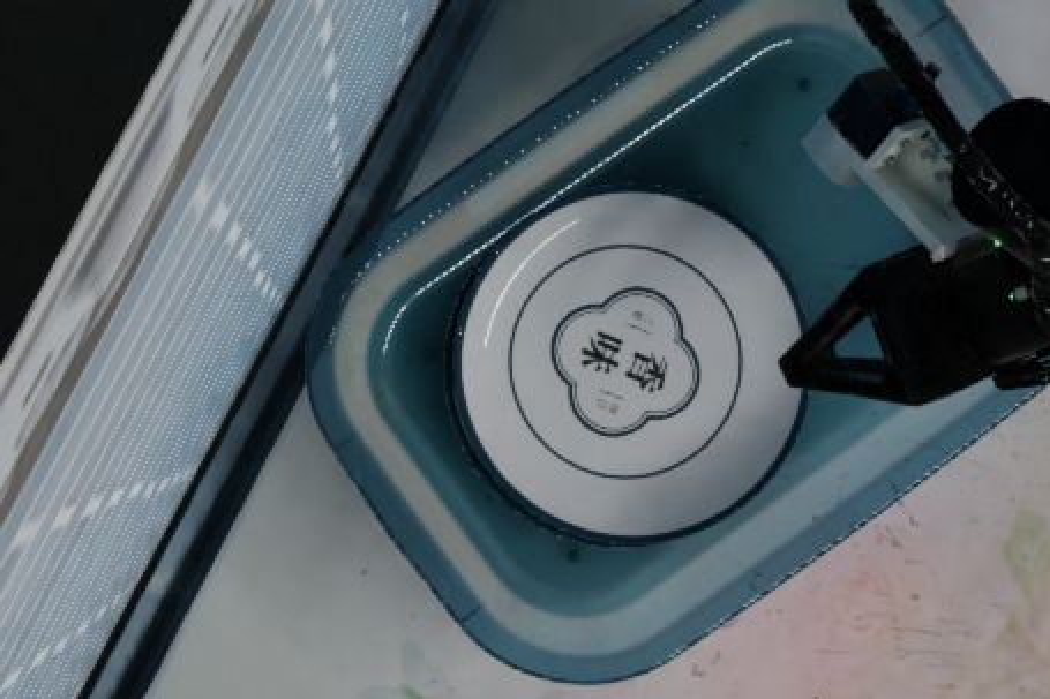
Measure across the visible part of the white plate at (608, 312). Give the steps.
Real size ≈ 18.0 cm
Edges: (631, 184), (631, 543)
Apparent size = 543 - 184 = 359 px
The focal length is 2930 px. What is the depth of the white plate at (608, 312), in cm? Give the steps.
Distance from the camera = focal length · real size / apparent size = 2930 · 18.0 / 359 = 146.9 cm
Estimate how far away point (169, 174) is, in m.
0.622
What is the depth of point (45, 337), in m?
0.557
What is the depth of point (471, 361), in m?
1.461
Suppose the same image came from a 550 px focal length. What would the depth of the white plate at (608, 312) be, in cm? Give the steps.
Distance from the camera = focal length · real size / apparent size = 550 · 18.0 / 359 = 27.6 cm
